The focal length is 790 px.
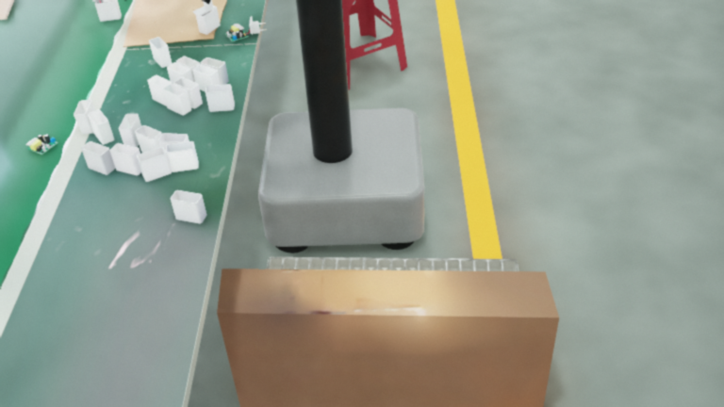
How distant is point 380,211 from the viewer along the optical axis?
2453 millimetres

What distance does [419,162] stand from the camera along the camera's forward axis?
253.5cm

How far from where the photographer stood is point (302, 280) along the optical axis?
1989 mm

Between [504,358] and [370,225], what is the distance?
0.694m

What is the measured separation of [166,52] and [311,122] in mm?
577

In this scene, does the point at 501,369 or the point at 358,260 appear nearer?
the point at 501,369

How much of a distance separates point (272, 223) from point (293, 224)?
0.215 ft

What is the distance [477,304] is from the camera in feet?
6.230

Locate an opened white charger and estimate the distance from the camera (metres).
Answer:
[238, 32], 2.129 metres

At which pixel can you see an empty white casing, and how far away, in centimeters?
(96, 153), 175.3 centimeters

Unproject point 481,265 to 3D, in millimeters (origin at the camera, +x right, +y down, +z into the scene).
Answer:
(370, 192, 2462)

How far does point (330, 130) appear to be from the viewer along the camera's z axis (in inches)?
96.96

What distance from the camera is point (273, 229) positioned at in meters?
2.509

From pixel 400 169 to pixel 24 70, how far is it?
1.122 meters

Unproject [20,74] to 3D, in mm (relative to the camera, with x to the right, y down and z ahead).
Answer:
(-893, -336, 2073)

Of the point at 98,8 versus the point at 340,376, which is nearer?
the point at 340,376

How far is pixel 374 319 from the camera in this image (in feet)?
6.244

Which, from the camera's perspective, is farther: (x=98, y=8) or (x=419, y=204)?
(x=419, y=204)

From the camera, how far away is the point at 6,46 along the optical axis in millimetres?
2187
